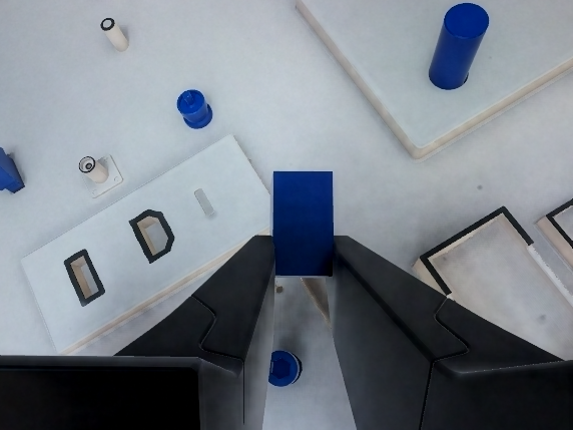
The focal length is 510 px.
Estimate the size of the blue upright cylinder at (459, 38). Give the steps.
Physical span ~ 3.9 cm
Endpoints: (438, 87), (474, 4)
Apparent span = sqrt((474 - 438)**2 + (87 - 4)**2) = 90 px
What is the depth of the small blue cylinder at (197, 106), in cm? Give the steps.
Physical span ~ 1.3 cm
Endpoints: (182, 115), (207, 102)
Apparent span = sqrt((207 - 182)**2 + (115 - 102)**2) = 28 px
Depth = focal length * physical span / apparent span = 510 * 1.3 / 28 = 23.7 cm
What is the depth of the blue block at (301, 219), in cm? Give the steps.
Physical span ~ 2.1 cm
Endpoints: (301, 171), (301, 277)
Apparent span = 277 - 171 = 106 px
Depth = focal length * physical span / apparent span = 510 * 2.1 / 106 = 10.1 cm
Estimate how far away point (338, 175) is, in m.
0.23
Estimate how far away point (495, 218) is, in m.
0.20
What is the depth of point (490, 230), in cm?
20.8
